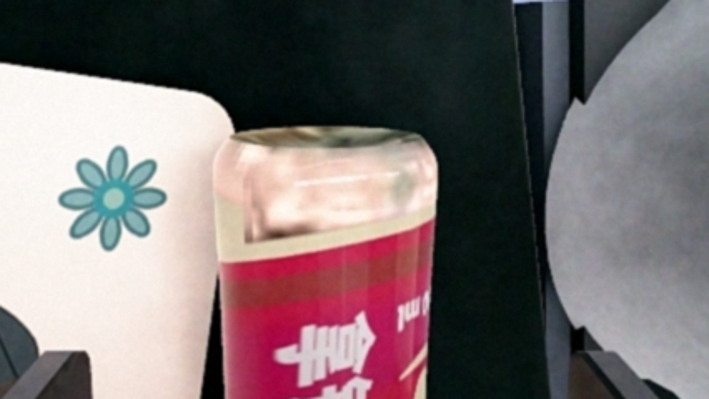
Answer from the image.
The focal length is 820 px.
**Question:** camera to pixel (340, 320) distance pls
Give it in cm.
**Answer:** Somewhere near 19.0cm.

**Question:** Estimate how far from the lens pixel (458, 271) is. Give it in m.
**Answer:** It's 0.266m away.

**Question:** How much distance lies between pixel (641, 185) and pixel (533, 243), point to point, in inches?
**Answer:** About 1.7in apart.

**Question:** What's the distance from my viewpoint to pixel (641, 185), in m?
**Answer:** Its depth is about 0.244m.

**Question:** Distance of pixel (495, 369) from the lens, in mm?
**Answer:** The camera is 278mm from pixel (495, 369).

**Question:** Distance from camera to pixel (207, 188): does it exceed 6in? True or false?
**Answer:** true

